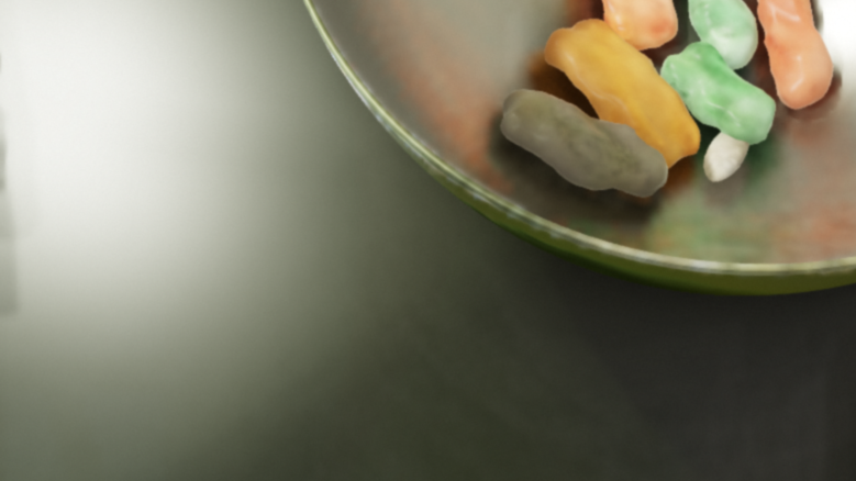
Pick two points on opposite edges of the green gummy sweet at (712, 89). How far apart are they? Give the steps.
True size ≈ 2.1 cm
Endpoints: (673, 54), (766, 137)
Size in the image = √((766 - 673)² + (137 - 54)²) = 125 px
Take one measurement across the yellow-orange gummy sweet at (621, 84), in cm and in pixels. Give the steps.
True size ≈ 2.9 cm
Endpoints: (568, 28), (687, 155)
Size in the image = √((687 - 568)² + (155 - 28)²) = 174 px
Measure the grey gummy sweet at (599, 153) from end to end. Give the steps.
True size ≈ 2.7 cm
Endpoints: (503, 116), (665, 180)
Size in the image = √((665 - 503)² + (180 - 116)²) = 174 px
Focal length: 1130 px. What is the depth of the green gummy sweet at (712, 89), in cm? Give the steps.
Distance = focal length × true size / size in the image = 1130 × 2.1 / 125 = 19.0 cm
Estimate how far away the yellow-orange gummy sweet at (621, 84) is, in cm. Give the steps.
Distance = focal length × true size / size in the image = 1130 × 2.9 / 174 = 18.8 cm
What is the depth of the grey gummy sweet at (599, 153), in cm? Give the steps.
Distance = focal length × true size / size in the image = 1130 × 2.7 / 174 = 17.5 cm
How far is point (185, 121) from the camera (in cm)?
19.8
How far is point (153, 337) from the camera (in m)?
0.187
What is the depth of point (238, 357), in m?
0.186
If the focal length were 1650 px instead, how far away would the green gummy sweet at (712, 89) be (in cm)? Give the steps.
Distance = focal length × true size / size in the image = 1650 × 2.1 / 125 = 27.7 cm
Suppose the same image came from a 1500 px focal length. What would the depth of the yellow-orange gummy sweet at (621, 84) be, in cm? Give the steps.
Distance = focal length × true size / size in the image = 1500 × 2.9 / 174 = 25.0 cm
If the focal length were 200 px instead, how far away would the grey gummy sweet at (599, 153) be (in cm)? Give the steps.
Distance = focal length × true size / size in the image = 200 × 2.7 / 174 = 3.1 cm
